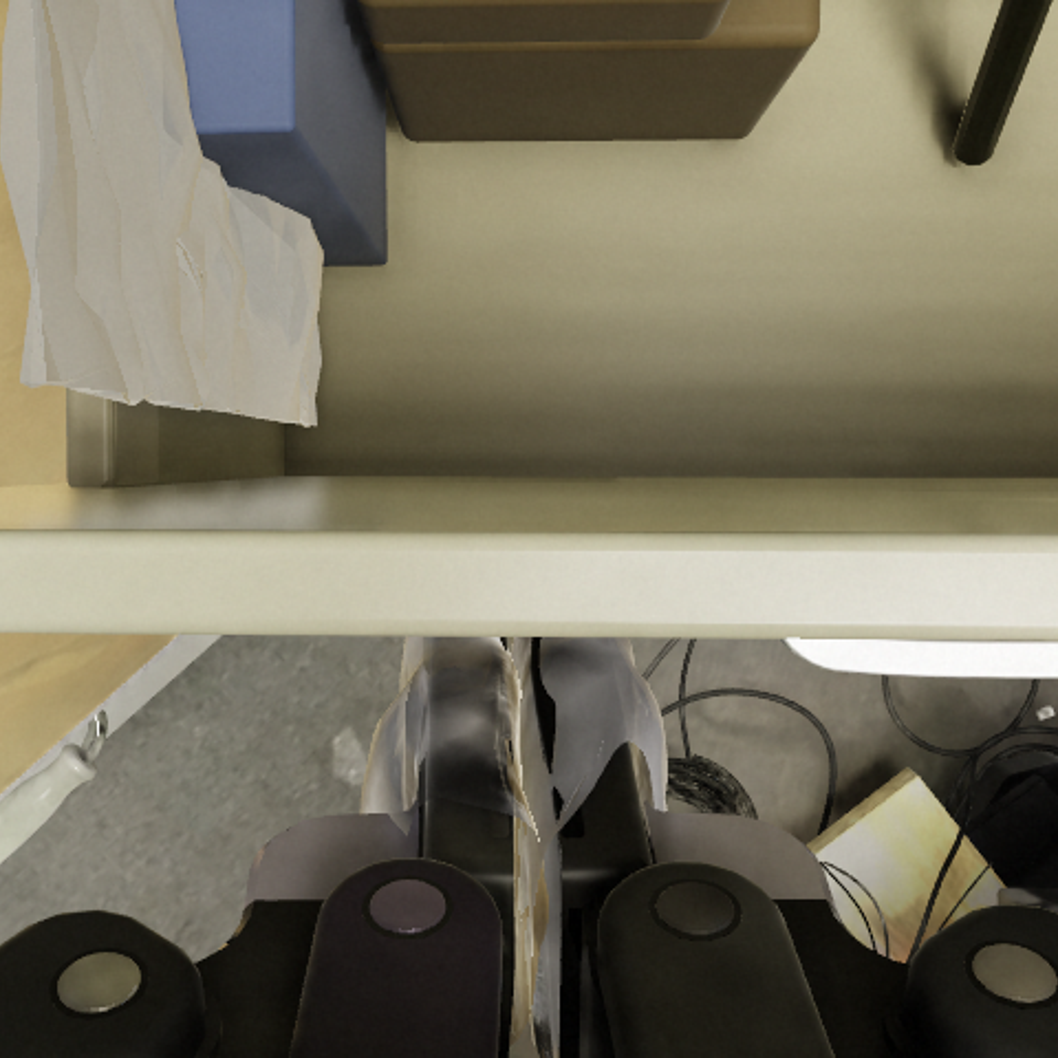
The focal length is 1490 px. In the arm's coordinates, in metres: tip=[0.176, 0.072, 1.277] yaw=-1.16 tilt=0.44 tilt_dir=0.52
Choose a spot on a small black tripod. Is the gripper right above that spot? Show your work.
Small black tripod: at (997, 71)
Where the gripper would land: (519, 481)
Offset right in the picture ≈ 0.106 m
Offset up in the picture ≈ 0.105 m
Picture right, in the arm's axes = (cos(yaw), sin(yaw)) = (cos(-1.16), sin(-1.16)) = (0.399, -0.917)
Picture up, in the arm's axes = (-sin(yaw), cos(yaw)) = (0.917, 0.399)
Move = offset right × picture right + offset up × picture up = 0.106 × (0.399, -0.917) + 0.105 × (0.917, 0.399) = (0.139, -0.055) m
Goal = tip + move = (0.176, 0.072) + (0.139, -0.055) = (0.315, 0.017) m
Length of the move = √(0.139² + (-0.055)²) = 0.149 m
Lined up (within 0.02 m)? 0.149 ≥ 0.02, so no
